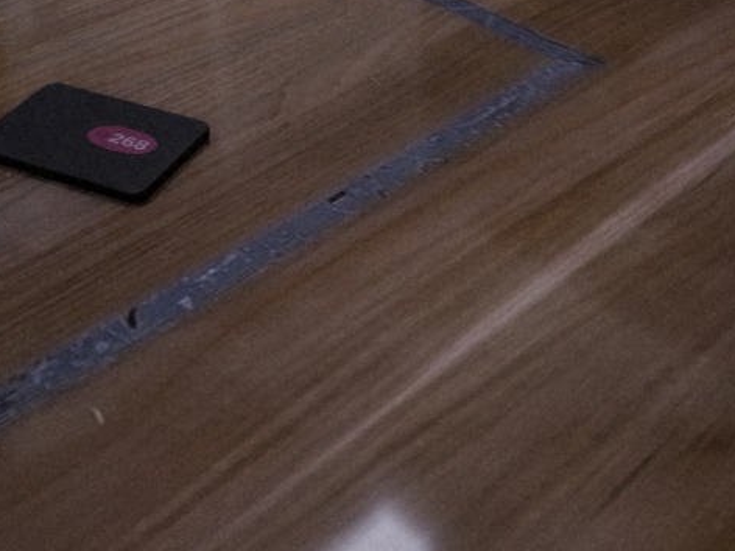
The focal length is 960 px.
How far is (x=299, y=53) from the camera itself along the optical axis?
540mm

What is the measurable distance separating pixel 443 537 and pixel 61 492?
0.127 m

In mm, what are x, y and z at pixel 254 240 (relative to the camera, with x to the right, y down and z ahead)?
(-49, -15, 418)

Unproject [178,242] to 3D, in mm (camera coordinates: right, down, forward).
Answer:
(-82, -14, 417)

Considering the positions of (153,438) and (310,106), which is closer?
(153,438)

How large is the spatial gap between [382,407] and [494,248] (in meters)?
0.103

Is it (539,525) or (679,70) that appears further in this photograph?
(679,70)

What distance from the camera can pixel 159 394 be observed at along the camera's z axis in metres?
0.352

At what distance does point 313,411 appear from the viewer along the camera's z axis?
0.347m

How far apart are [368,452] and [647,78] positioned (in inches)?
11.73

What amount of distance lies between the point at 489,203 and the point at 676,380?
124mm

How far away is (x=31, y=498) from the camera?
0.319 meters

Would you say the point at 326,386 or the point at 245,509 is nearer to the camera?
the point at 245,509

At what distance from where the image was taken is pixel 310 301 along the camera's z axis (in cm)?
39.0

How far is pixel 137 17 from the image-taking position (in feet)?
1.866

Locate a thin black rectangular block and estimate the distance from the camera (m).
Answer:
(72, 154), 0.453 m

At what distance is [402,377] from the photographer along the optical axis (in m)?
0.359

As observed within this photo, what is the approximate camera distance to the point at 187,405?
34.9 cm
